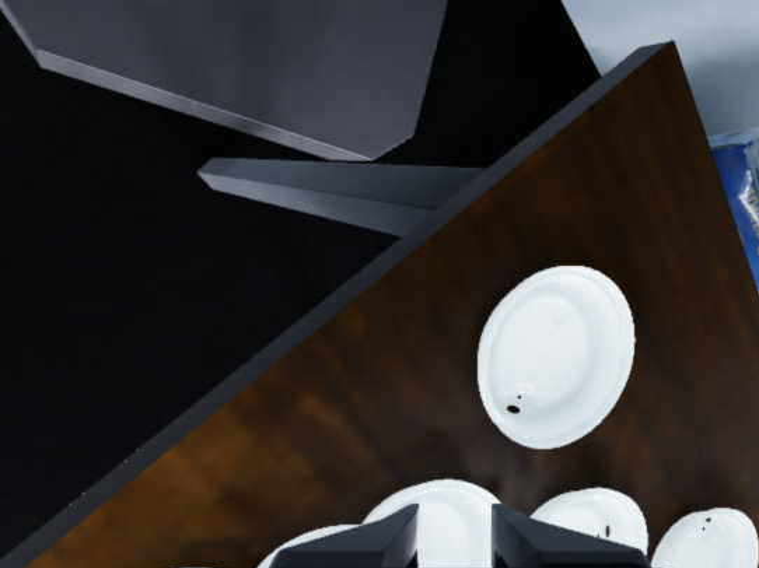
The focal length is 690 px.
Prompt: Relative to the gripper's current aim, how far over and up or down is point x=328, y=532?
Response: 0.053 metres left, 0.055 metres down.

Prompt: what's the forward distance to the white cup lid located at x=562, y=382 from the fingertips along the tool axis
Response: About 0.165 metres.

Prompt: How far is point x=562, y=382 beyond where the jaws currently end, along the gripper axis?
Response: About 0.165 metres.

Prompt: How much reach is still needed along the approach axis to get level with point x=328, y=532?
Response: About 0.092 metres.

Prompt: Report the distance point x=558, y=409 lies ahead of the fingertips along the gripper's heading.
Response: About 0.168 metres.

